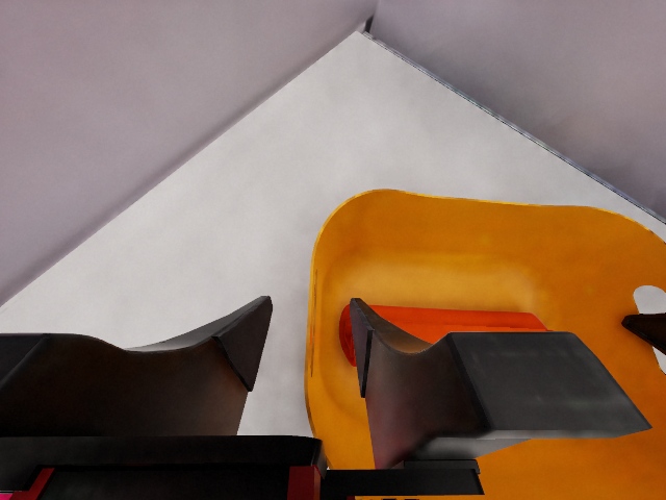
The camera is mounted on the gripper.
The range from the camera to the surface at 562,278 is 28.1 cm.
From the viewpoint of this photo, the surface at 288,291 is 28.3 cm away.
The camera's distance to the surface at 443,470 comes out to 6.3 cm.
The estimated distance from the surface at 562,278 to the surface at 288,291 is 31.8 cm.
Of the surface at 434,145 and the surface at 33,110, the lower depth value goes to the surface at 33,110.
